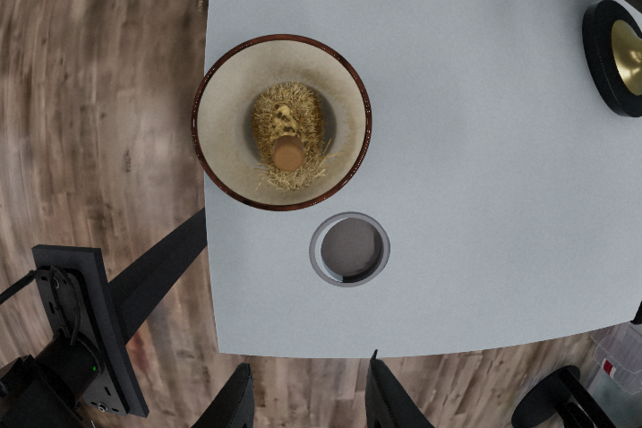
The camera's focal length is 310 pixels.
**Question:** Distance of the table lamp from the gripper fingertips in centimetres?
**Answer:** 35.3 cm

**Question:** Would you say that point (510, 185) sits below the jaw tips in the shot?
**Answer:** no

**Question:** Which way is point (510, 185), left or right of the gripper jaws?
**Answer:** right

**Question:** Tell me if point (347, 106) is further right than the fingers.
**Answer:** yes

